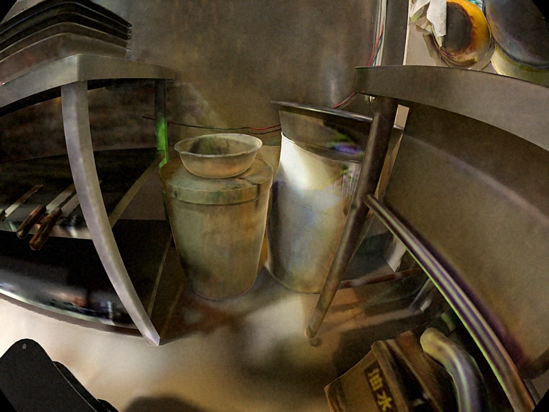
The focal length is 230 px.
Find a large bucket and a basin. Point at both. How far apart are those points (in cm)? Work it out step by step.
Large bucket: at (216, 228), depth ≈ 61.7 cm
Basin: at (226, 151), depth ≈ 77.9 cm
Gap in the image plane ≈ 25.7 cm
Depth gap = 77.9 - 61.7 = 16.2 cm
Distance = sqrt(gap in the image plane^2 + depth gap^2) = sqrt(25.7^2 + 16.2^2) = 30.4 cm
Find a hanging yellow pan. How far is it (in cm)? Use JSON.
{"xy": [466, 35], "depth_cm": 41.1}
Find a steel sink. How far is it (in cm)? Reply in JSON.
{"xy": [470, 186], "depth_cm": 20.3}
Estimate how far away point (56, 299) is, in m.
0.48
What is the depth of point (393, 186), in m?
0.36
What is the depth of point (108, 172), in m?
0.57
